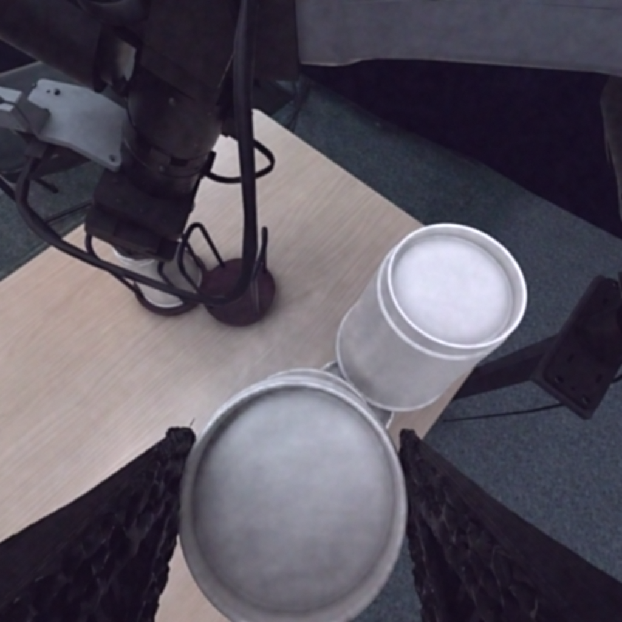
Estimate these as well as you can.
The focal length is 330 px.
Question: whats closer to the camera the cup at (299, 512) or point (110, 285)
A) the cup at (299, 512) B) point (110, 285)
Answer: A

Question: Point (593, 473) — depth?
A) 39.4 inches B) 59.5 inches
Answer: A

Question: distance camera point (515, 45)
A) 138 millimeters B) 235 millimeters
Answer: A

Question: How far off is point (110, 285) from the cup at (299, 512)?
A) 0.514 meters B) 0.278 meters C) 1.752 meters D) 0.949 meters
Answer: A

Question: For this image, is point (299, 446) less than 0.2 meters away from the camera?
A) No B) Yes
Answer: B

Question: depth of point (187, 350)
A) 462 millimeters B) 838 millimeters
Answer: A

